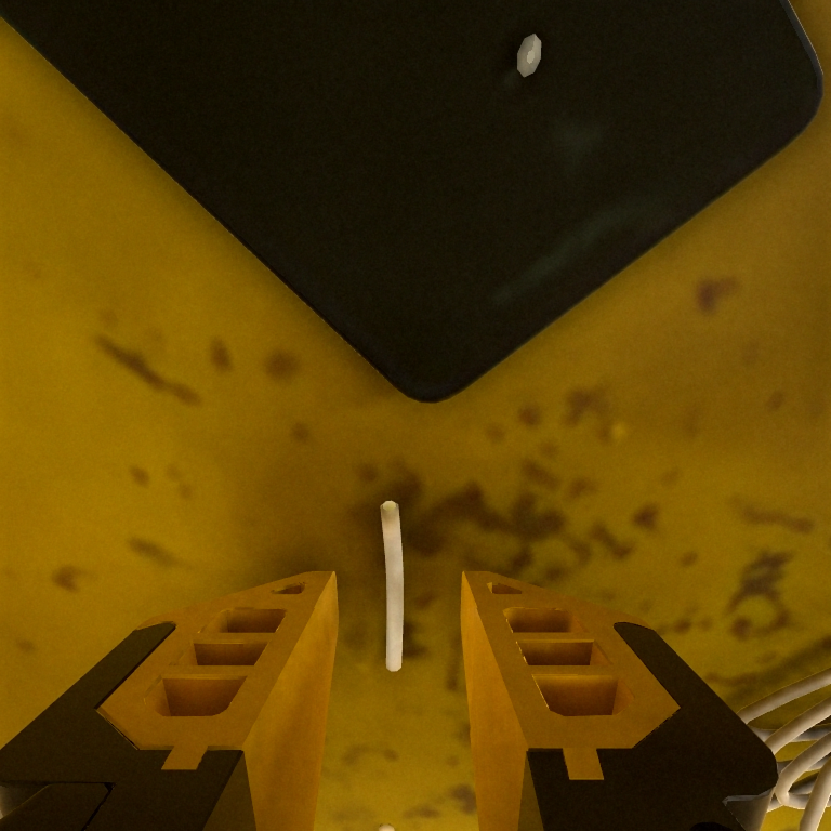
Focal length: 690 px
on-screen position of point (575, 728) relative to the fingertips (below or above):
below
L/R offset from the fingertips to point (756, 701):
right 8.1 centimetres
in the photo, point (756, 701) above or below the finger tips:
below
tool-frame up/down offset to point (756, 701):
down 3.6 centimetres
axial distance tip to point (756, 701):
0.6 centimetres
